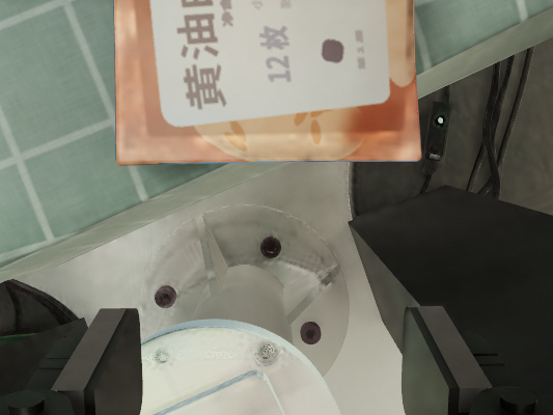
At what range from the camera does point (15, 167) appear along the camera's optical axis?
0.289 metres

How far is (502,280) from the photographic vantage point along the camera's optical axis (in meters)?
0.511

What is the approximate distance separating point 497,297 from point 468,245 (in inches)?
6.64

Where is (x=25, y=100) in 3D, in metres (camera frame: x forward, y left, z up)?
(0.287, 0.092, 0.039)

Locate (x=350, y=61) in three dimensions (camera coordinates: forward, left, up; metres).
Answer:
(0.238, -0.022, 0.044)

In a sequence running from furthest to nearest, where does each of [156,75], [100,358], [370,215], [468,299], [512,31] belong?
[370,215]
[468,299]
[512,31]
[156,75]
[100,358]

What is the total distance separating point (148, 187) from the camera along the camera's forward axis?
29.0 cm

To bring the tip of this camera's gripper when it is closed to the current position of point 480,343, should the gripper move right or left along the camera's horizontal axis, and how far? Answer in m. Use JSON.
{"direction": "right", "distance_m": 0.038}

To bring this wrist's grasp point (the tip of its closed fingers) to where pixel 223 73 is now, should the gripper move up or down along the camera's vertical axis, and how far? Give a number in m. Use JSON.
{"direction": "up", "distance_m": 0.070}

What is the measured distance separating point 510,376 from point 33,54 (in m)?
0.218

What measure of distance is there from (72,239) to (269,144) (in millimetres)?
128

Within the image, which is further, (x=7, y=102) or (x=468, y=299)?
(x=468, y=299)

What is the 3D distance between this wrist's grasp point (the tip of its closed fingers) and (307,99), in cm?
10.7

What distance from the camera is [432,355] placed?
0.423 ft

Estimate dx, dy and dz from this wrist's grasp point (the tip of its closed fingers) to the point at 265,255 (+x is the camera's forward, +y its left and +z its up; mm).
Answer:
(842, 14, -31)

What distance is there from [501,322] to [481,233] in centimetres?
24.6

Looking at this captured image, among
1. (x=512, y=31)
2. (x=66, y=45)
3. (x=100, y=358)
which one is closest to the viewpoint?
(x=100, y=358)

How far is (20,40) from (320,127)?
0.397 feet

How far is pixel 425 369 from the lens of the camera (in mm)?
134

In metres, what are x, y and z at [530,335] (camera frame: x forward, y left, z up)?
(0.398, -0.128, -0.065)

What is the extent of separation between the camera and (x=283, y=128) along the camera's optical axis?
24.0 cm

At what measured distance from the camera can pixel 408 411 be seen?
0.151 m

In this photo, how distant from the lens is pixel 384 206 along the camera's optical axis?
1039 millimetres

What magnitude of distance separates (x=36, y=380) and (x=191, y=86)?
0.128 metres

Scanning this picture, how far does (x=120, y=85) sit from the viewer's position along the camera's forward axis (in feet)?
0.783

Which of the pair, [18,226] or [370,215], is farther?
[370,215]

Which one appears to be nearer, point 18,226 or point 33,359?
point 18,226
